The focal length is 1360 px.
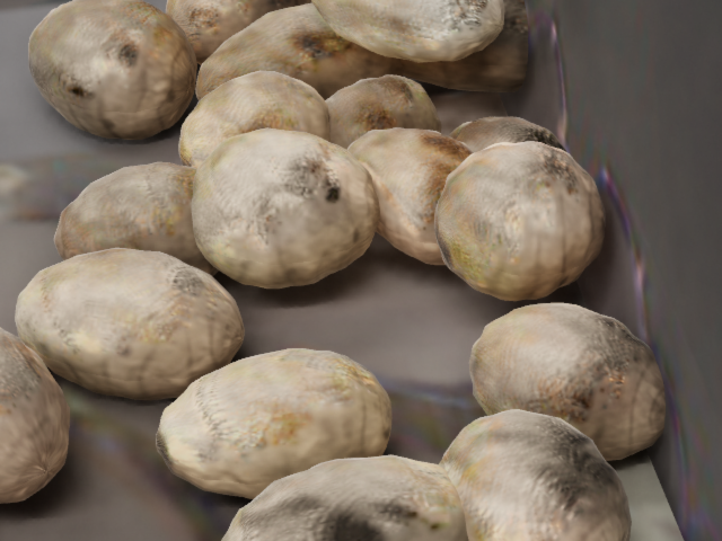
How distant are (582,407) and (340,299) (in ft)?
0.294

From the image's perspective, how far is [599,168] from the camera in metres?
0.375

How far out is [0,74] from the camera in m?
0.467

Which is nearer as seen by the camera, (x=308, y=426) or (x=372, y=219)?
(x=308, y=426)

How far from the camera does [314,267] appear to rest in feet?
1.211

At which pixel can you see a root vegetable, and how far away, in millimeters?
(113, 42), 421 millimeters

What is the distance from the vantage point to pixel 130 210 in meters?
0.370

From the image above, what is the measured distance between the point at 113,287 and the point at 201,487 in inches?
2.27

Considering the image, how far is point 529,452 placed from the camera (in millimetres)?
306

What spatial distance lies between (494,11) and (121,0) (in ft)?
0.396

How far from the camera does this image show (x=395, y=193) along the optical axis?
37.4 cm

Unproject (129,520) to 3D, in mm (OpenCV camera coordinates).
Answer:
(-57, 61, 333)

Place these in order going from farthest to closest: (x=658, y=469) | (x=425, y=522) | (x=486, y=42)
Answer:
(x=486, y=42)
(x=658, y=469)
(x=425, y=522)

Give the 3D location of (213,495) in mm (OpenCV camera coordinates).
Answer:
(-37, 56, 340)

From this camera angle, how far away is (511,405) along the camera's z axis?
33.8 cm

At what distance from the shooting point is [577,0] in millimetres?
381

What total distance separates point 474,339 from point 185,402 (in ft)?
0.308

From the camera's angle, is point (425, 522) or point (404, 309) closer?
point (425, 522)
